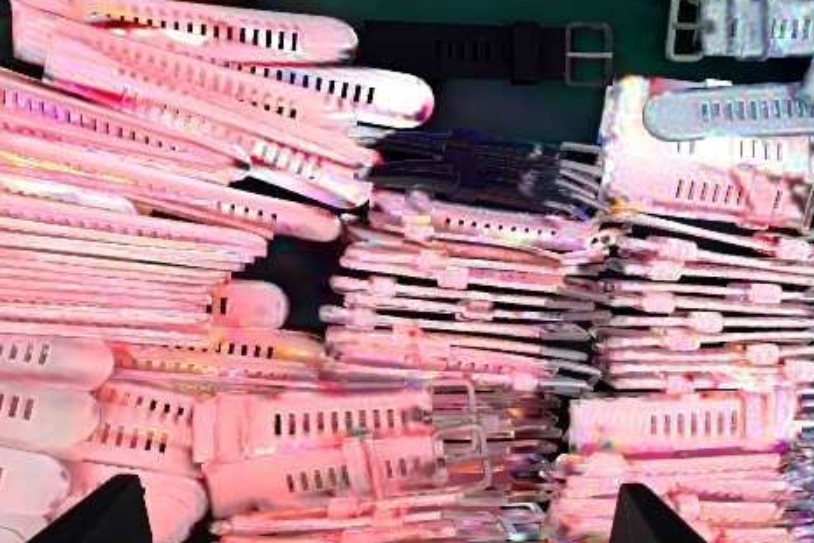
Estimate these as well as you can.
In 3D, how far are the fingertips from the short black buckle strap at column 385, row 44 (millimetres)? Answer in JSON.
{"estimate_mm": 230}
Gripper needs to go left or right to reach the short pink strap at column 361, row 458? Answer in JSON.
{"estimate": "left"}
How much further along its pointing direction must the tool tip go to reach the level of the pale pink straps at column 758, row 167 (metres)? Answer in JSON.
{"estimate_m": 0.208}
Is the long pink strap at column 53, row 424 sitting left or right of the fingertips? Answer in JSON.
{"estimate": "left"}
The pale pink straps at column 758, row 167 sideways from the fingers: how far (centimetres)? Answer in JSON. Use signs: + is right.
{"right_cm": 13.3}
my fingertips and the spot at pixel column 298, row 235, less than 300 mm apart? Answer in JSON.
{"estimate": true}
